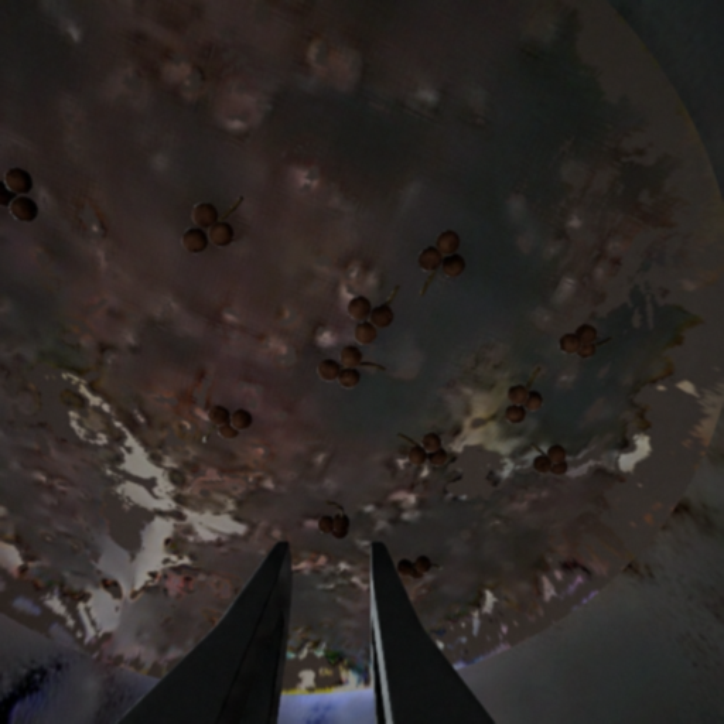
Query: If the gripper were to line up with the spot at (648, 307), would it shift left or right?
Result: right
Query: How far left/right, up/down and in/out from the fingertips is the spot at (0, 374) (centimeters)? Digits only. Count right and down and forward as positive.
Result: -7.6, -4.5, +1.4
Query: Need the vertical delta between the gripper's pointing axis and the spot at (648, 307) in end-effector coordinates. (in centimeters) Digits only. Positive means down.
Result: -6.2
Query: the spot at (324, 96) less than 4.5 centimetres from the end effector fingertips
True or false?
Result: False.
